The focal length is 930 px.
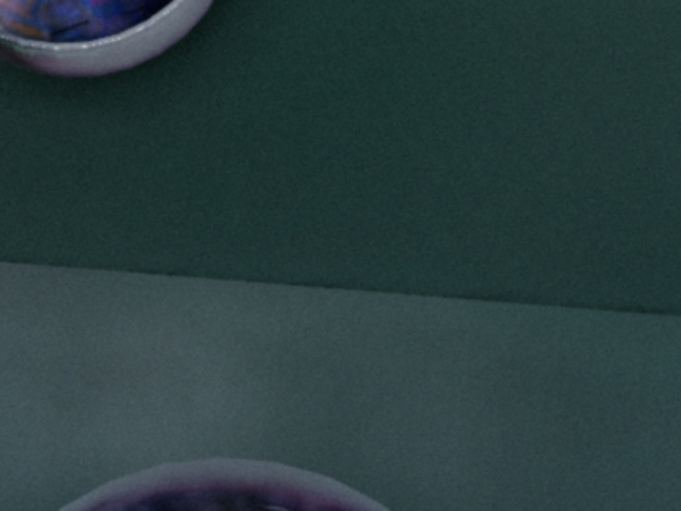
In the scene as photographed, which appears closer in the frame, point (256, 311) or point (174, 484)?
point (174, 484)

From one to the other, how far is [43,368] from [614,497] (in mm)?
115

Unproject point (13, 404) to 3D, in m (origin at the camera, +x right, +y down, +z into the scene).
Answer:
(-0.064, 0.029, 0.176)

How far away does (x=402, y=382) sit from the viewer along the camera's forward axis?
0.18 metres

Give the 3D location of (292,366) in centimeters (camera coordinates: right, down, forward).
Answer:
(-1.0, 2.2, 18.2)

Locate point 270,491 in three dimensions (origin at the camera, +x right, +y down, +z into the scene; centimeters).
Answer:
(-0.7, 2.4, 9.3)

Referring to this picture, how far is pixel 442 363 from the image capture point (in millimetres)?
185

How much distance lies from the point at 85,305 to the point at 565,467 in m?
0.10

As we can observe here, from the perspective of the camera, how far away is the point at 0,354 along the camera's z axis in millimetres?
176

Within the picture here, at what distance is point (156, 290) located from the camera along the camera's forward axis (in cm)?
17.9

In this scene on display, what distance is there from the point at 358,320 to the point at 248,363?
0.02 meters

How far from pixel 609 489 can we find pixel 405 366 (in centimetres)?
4.7

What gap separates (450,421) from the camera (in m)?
0.18

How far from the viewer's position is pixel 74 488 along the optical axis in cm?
17.7

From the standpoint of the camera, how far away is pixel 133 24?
17.4cm

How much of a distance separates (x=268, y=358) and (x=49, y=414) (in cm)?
4.4

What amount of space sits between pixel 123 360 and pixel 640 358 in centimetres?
10.2

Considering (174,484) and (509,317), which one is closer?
(174,484)

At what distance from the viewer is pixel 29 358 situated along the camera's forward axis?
0.578 ft

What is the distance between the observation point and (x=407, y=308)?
18.5cm
